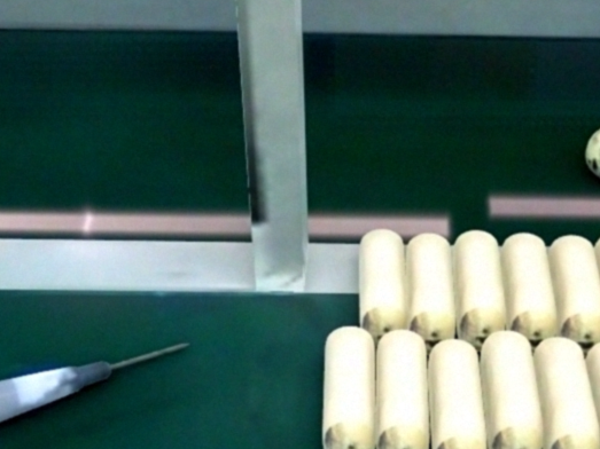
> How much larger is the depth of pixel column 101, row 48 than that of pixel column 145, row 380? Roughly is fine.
Around 31cm, I think.
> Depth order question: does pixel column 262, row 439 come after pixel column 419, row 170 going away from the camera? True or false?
False
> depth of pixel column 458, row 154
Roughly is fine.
89cm.
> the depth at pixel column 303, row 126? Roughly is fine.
That's 73cm.
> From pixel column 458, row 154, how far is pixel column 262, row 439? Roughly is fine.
Somewhere around 32cm.
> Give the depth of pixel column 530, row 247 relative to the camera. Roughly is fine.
Its depth is about 74cm.
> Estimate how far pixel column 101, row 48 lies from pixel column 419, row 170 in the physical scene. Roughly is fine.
33cm or so.
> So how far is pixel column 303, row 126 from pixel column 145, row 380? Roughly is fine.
~19cm
